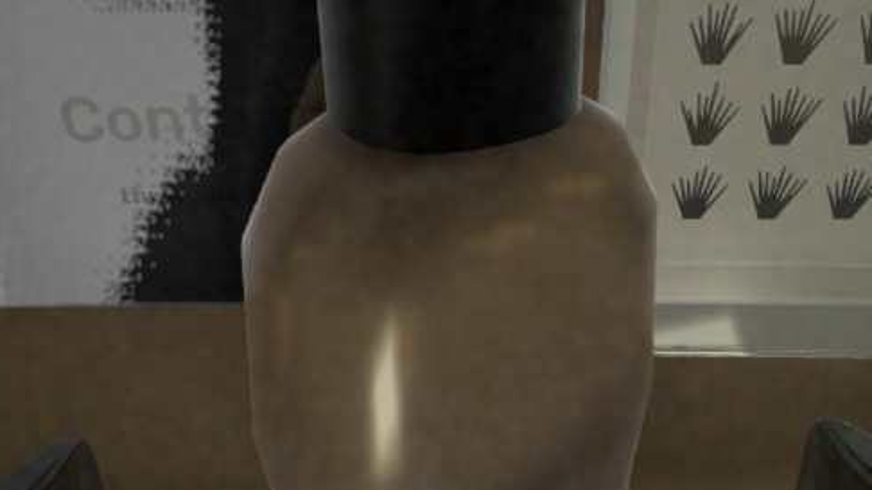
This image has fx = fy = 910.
### At what distance from the camera does pixel 112,171 appear, in centimeters? Just the number.
11.9

### At what distance from the camera does pixel 304,169 appear, in centimeters? Just the number.
9.4

### At what distance from the camera does pixel 539,108 appear, in centimeters? Just the number.
9.0

### In the gripper frame, how far must I translate up or down so I'm aligned with pixel 539,108, in centimeters?
3.8 up

### Using the camera on the wrist, should the hand be nudged up or down to point right at pixel 304,169?
up

### Where is pixel 112,171 left-right relative to the gripper fingers, and how far, in centimeters?
4.2 to the left

### Where does pixel 304,169 sit laterally compared with the fingertips, in centimeters?
1.4 to the left

